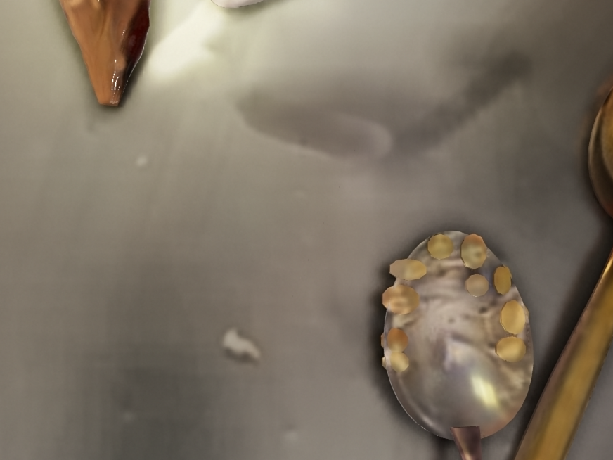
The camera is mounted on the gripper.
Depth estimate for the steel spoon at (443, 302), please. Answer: The depth is 10.5 inches.
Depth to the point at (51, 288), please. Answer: 9.7 inches.
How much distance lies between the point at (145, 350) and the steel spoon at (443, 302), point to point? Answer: That's roughly 3.7 inches.
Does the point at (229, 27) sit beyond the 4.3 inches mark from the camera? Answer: yes
